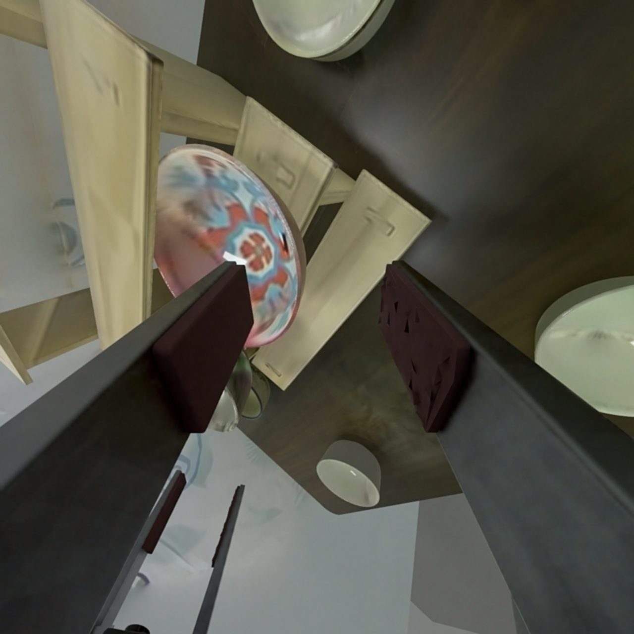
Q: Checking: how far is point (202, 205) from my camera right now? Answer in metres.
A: ~0.162 m
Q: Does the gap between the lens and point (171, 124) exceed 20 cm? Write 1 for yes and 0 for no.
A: 0
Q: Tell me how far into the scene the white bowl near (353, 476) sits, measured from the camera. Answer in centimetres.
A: ~43.2 cm
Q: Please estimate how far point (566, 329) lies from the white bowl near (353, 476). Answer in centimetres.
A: ~39.2 cm
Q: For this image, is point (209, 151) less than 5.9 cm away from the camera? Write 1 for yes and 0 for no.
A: 0
